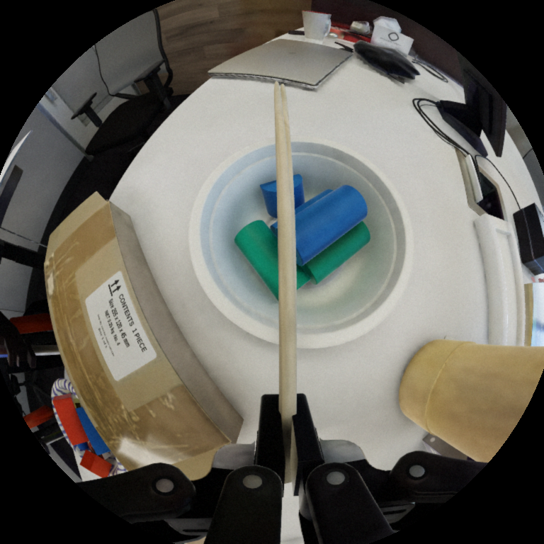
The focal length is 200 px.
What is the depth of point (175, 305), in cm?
17.0
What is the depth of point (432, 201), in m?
0.187
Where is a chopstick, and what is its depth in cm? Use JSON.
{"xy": [288, 272], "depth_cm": 6.3}
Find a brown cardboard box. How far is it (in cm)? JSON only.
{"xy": [127, 395], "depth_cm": 10.3}
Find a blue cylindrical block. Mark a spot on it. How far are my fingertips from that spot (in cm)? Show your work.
Where the fingertips would meet: pixel (284, 411), depth ≈ 6.8 cm
Blue cylindrical block: pixel (329, 219), depth ≈ 11.5 cm
Forward = object depth − fingertip depth = 11.5 − 6.8 = 4.7 cm
Right of the fingertips ≈ 3.0 cm
Down from the fingertips ≈ -9.0 cm
Distance = √(forward² + right² + down²) = √(4.7² + 3.0² + (-9.0)²) = 10.6 cm
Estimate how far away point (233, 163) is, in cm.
12.8
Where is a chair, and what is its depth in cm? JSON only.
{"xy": [149, 103], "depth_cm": 62.2}
